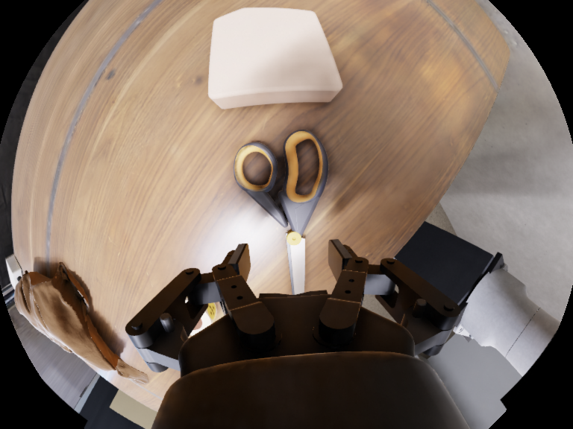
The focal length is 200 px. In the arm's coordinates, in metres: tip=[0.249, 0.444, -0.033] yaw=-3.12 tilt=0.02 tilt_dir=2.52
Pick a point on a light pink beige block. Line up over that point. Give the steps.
Light pink beige block: pixel (283, 67)
Spot straight below the gripper: (286, 230)
Gap right in the image ~ 0.002 m
Gap up in the image ~ 0.150 m
Image right, in the arm's axes = (cos(yaw), sin(yaw)) = (cos(-3.12), sin(-3.12)) = (-1.000, -0.022)
Image up, in the arm's axes = (-sin(yaw), cos(yaw)) = (0.022, -1.000)
Move = gap right * image right + gap up * image up = 0.002 * (-1.000, -0.022) + 0.150 * (0.022, -1.000) = (0.001, -0.150) m
Goal = tip + move = (0.249, 0.444) + (0.001, -0.150) = (0.250, 0.294) m
Distance to move = sqrt(0.001**2 + (-0.150)**2) = 0.150 m
Lined up already (within 0.02 m)? 0.150 >= 0.02, so no
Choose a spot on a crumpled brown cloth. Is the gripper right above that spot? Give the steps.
Crumpled brown cloth: pixel (80, 307)
Spot straight below the gripper: (286, 230)
Gap right in the image ~ -0.404 m
Gap up in the image ~ -0.144 m
Image right, in the arm's axes = (cos(yaw), sin(yaw)) = (cos(-3.12), sin(-3.12)) = (-1.000, -0.022)
Image up, in the arm's axes = (-sin(yaw), cos(yaw)) = (0.022, -1.000)
Move = gap right * image right + gap up * image up = -0.404 * (-1.000, -0.022) + (-0.144) * (0.022, -1.000) = (0.401, 0.153) m
Goal = tip + move = (0.249, 0.444) + (0.401, 0.153) = (0.650, 0.597) m
Distance to move = sqrt(0.401**2 + 0.153**2) = 0.429 m
Lined up (within 0.02 m)? 0.429 >= 0.02, so no
